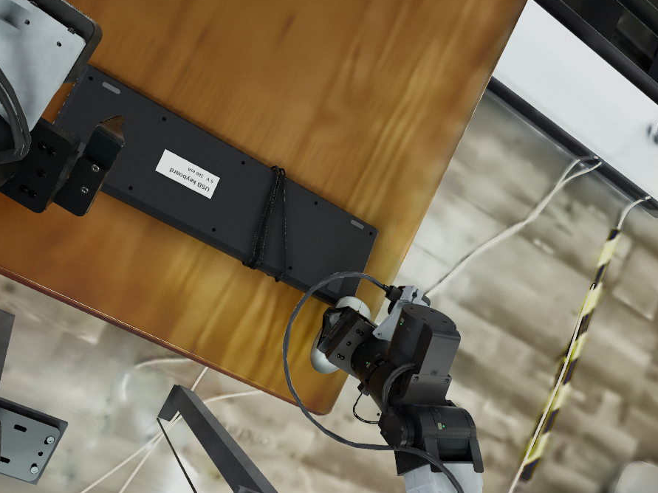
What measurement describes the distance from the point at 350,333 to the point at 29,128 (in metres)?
0.467

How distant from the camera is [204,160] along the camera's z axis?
0.799 metres

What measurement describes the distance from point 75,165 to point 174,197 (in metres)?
0.361

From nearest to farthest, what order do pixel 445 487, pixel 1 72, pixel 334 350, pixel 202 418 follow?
pixel 1 72 → pixel 445 487 → pixel 334 350 → pixel 202 418

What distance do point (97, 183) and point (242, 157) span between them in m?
0.411

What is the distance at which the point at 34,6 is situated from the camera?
348 mm

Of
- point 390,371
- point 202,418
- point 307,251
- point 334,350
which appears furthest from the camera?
point 202,418

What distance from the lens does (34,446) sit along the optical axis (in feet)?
2.443

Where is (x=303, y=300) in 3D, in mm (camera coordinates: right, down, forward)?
(-28, 60, 693)

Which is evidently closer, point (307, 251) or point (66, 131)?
point (66, 131)

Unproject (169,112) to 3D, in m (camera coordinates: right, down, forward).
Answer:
(-0.198, -0.167, 0.784)

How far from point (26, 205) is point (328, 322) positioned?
481mm

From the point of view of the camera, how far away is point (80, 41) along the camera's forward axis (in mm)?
355

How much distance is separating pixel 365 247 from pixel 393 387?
0.266 meters

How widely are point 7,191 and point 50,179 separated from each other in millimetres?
35

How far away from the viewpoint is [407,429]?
61.3cm

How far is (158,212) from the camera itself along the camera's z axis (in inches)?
30.27

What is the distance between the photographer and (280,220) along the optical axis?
840mm

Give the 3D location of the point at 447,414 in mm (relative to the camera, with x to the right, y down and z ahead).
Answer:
(117, 167, 631)

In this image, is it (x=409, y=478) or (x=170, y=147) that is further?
(x=170, y=147)

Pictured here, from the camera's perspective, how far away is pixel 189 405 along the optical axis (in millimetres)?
1437

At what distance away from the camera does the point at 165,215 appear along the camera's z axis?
0.771m

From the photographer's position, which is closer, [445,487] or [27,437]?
[445,487]
